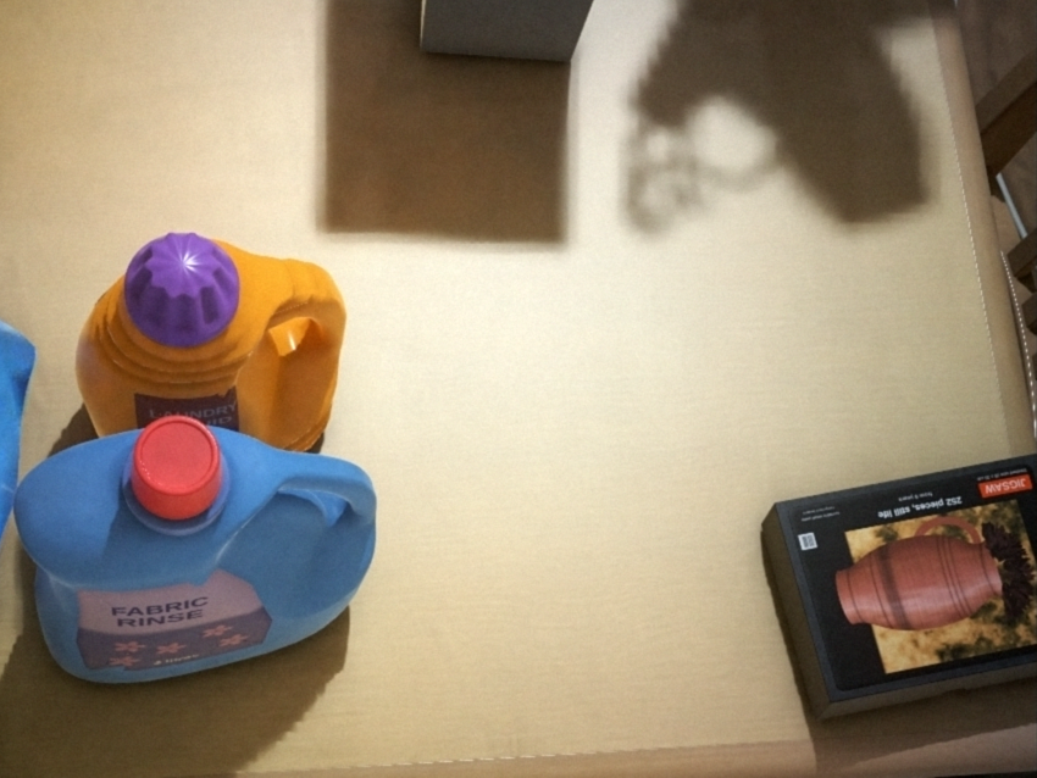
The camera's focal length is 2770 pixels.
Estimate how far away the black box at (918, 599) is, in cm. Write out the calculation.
True size ~ 15.1 cm
Edges: (896, 479), (937, 695)
Size in pixels = sqrt((937 - 896)**2 + (695 - 479)**2) = 220 px
Distance from the camera = focal length * true size / size in pixels = 2770 * 15.1 / 220 = 190.1 cm
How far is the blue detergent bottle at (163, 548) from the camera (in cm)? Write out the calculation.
True size ~ 22.5 cm
Edges: (35, 580), (375, 496)
Size in pixels = sqrt((375 - 35)**2 + (580 - 496)**2) = 350 px
Distance from the camera = focal length * true size / size in pixels = 2770 * 22.5 / 350 = 178.1 cm
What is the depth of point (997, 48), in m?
3.005
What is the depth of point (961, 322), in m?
2.022
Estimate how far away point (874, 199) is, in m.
2.052
